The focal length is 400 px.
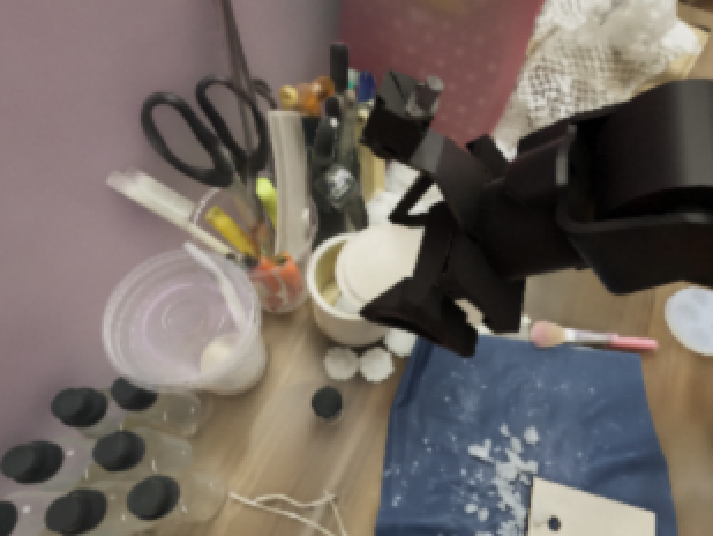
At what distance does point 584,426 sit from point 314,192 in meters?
0.314

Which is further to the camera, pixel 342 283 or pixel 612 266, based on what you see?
pixel 342 283

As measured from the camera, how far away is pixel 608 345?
363 millimetres

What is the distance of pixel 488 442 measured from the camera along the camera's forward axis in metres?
0.324

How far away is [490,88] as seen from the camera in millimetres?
373

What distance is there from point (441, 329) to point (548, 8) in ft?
1.129

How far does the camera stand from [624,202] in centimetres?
15.0

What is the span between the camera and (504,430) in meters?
0.327

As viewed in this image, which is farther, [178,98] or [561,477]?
[561,477]

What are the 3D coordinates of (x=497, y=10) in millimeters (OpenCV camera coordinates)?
(117, -208, 342)

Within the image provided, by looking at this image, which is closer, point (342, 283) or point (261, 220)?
point (342, 283)

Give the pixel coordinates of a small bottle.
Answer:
(181, 419)

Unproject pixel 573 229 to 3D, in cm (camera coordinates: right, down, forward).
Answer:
(8.9, -1.5, 16.1)

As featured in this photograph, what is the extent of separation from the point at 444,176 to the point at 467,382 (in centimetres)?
22.3

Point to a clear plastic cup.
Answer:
(192,315)

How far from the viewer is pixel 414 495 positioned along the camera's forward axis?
30.7cm

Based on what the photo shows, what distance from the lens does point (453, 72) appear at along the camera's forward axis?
382 mm

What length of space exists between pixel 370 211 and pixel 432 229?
13.4 cm

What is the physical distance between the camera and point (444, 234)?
21.4 cm

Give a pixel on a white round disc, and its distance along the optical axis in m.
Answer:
(702, 322), 0.371 m
